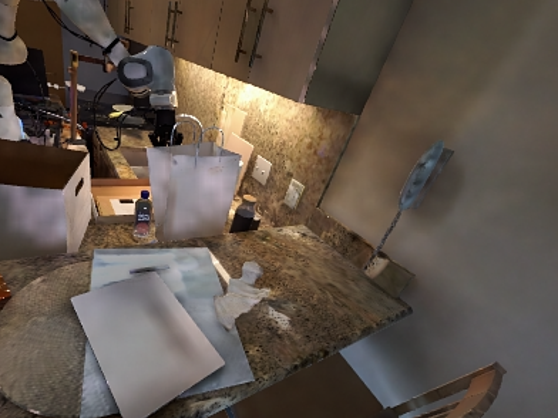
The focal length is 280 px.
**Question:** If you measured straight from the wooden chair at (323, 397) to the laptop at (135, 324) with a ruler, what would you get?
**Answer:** About 25.3 inches

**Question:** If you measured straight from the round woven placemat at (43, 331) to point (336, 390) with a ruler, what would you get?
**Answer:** About 33.3 inches

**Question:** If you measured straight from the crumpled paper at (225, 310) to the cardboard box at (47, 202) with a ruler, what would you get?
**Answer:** About 21.1 inches

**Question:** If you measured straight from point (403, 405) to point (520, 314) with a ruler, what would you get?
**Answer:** About 15.1 inches

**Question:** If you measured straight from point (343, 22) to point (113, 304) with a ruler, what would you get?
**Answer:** About 35.6 inches

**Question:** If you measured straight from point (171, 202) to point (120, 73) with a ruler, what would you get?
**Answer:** About 16.8 inches

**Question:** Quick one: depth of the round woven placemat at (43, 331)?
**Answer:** About 17.2 inches

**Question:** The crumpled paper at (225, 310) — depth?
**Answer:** About 24.4 inches

